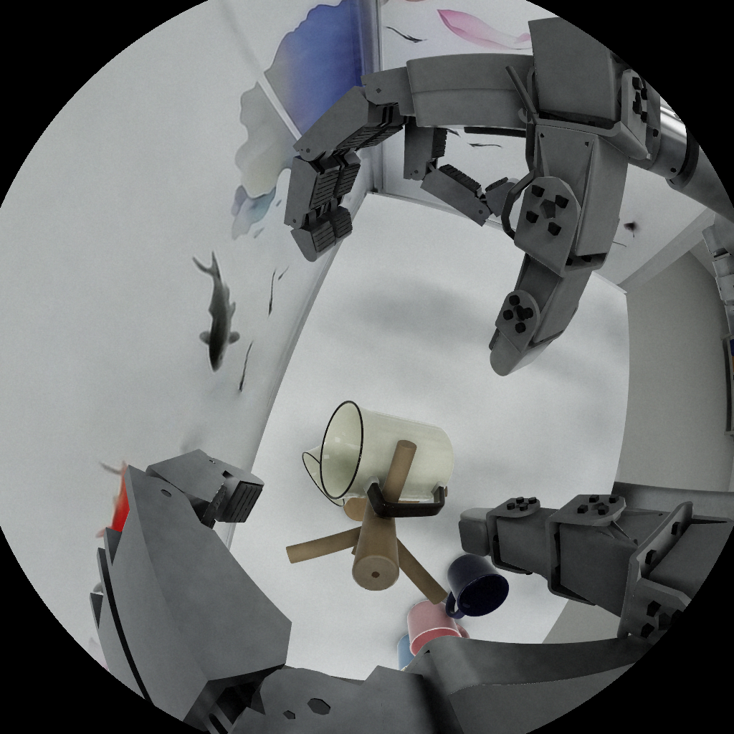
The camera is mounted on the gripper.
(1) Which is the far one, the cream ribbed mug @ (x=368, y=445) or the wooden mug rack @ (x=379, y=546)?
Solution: The cream ribbed mug
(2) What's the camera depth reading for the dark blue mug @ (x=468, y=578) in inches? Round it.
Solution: 12 inches
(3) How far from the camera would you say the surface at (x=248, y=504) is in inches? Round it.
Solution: 4 inches
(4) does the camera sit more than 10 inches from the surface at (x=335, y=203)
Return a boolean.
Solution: False
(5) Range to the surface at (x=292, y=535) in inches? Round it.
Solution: 16 inches
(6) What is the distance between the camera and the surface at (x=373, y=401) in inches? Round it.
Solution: 17 inches
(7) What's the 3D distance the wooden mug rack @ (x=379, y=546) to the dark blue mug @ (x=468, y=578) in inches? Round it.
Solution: 12 inches
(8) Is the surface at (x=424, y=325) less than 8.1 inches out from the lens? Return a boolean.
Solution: False
